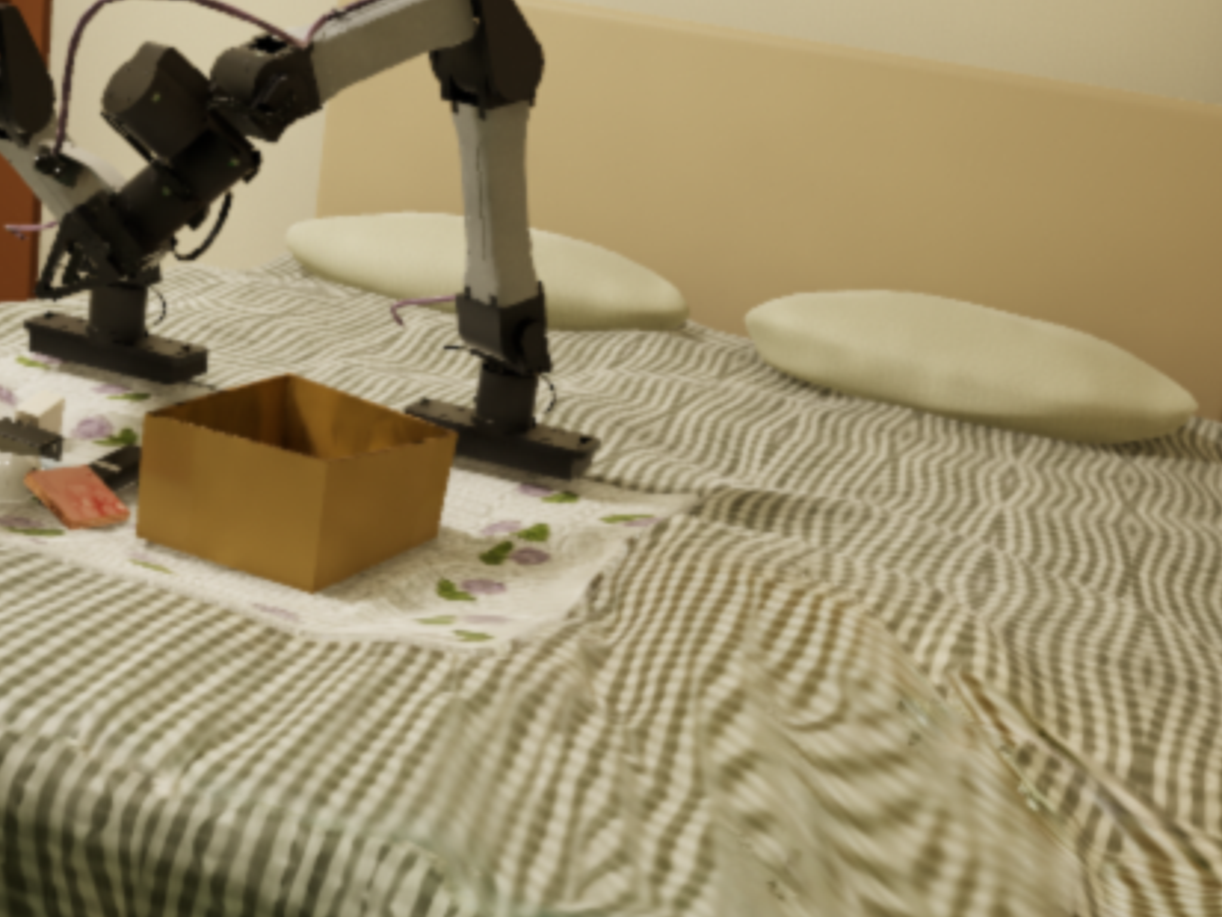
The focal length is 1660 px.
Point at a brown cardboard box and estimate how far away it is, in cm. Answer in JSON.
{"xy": [238, 498], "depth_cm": 138.2}
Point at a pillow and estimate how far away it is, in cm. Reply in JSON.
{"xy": [948, 362], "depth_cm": 225.9}
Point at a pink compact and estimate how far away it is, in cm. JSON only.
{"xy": [63, 486], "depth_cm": 147.7}
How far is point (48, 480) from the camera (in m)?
1.473
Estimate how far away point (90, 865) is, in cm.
99.3
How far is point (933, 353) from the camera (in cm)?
227.0
